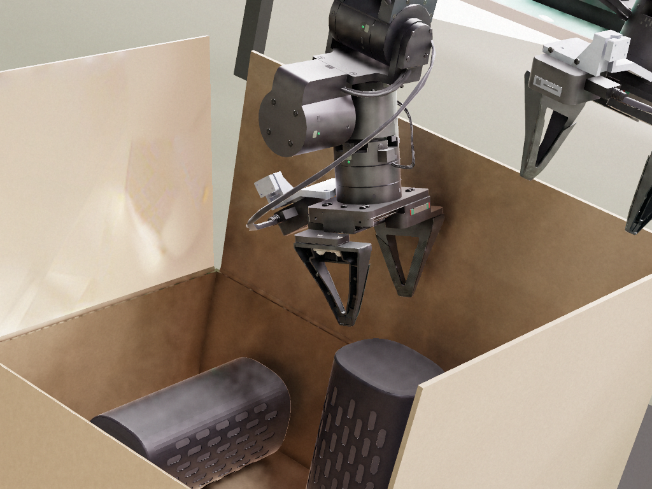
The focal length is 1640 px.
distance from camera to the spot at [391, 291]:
1.56 m
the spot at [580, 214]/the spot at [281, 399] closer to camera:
the spot at [580, 214]
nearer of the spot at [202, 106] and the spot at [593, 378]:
the spot at [593, 378]
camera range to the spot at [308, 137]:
1.33 m
